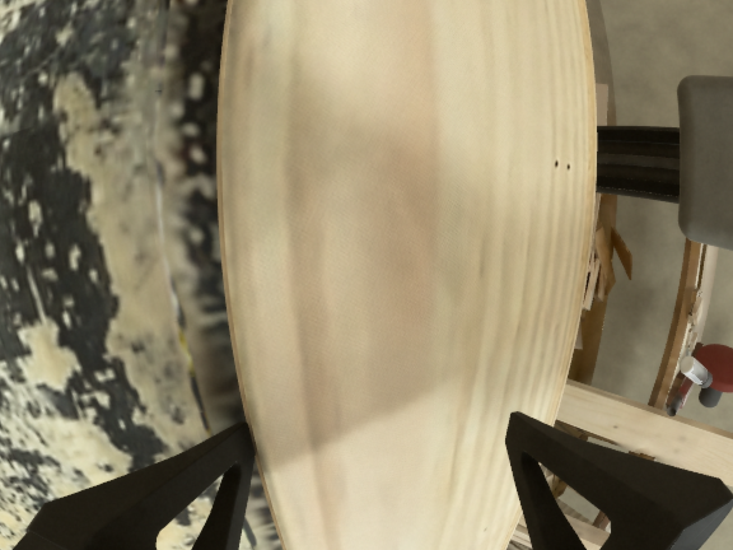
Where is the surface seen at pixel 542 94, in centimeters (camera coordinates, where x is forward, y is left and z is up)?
(12.9, -7.7, 8.3)

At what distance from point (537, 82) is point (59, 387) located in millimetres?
219

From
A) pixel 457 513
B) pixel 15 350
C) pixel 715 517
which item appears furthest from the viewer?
pixel 457 513

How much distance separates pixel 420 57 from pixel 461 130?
2.9cm

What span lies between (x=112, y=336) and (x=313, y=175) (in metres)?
0.079

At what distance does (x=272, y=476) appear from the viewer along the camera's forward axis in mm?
103

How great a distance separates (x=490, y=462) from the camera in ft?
0.550

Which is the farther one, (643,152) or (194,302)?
(643,152)

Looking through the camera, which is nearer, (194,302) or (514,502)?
(194,302)

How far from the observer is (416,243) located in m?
0.113

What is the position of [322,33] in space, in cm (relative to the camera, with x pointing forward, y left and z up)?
(8.3, 1.3, 6.9)

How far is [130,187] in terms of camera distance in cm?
8.4

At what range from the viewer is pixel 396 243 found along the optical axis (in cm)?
10.9

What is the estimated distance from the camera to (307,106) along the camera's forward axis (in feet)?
0.285

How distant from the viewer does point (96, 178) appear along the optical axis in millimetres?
78

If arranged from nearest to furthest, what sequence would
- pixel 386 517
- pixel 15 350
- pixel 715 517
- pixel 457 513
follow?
pixel 715 517, pixel 15 350, pixel 386 517, pixel 457 513

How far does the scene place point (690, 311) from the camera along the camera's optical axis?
76.0cm

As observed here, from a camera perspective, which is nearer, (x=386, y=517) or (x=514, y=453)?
(x=514, y=453)

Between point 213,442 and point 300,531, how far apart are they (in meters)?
0.067

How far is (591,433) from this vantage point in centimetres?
106.0

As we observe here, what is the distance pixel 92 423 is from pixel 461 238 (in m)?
0.147

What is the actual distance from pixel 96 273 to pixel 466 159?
12.6cm

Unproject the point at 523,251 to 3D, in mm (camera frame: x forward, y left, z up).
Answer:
(140, -67, 11)
